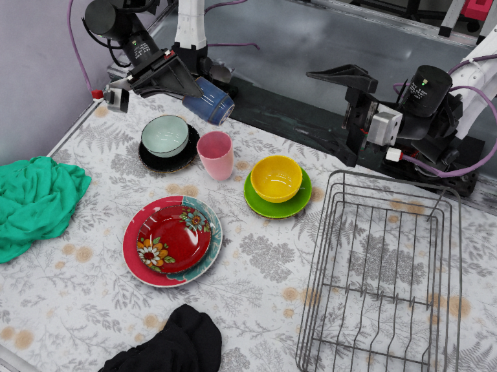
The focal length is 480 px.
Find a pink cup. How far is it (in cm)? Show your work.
Pixel: (217, 143)
Edges: (210, 131), (225, 179)
Size in the image = sqrt((225 - 210)^2 + (179 - 131)^2) = 50 px
True size ≈ 11.8 cm
Depth = focal length * true size / size in the image = 480 * 11.8 / 50 = 113.3 cm
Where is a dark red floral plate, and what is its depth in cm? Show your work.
Pixel: (159, 247)
Edges: (136, 239), (211, 239)
Size in the image = 211 - 136 = 75 px
True size ≈ 16.2 cm
Depth = focal length * true size / size in the image = 480 * 16.2 / 75 = 103.7 cm
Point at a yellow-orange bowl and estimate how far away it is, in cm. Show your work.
Pixel: (286, 175)
Edges: (259, 160), (294, 195)
Size in the image = sqrt((294 - 259)^2 + (195 - 160)^2) = 49 px
True size ≈ 11.3 cm
Depth = focal length * true size / size in the image = 480 * 11.3 / 49 = 110.7 cm
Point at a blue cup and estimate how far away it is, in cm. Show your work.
Pixel: (211, 103)
Edges: (198, 116), (219, 88)
Size in the image = sqrt((219 - 198)^2 + (116 - 88)^2) = 35 px
True size ≈ 6.4 cm
Depth = focal length * true size / size in the image = 480 * 6.4 / 35 = 87.8 cm
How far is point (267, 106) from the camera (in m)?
1.229
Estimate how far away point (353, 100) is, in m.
0.790
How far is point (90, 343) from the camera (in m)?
0.943
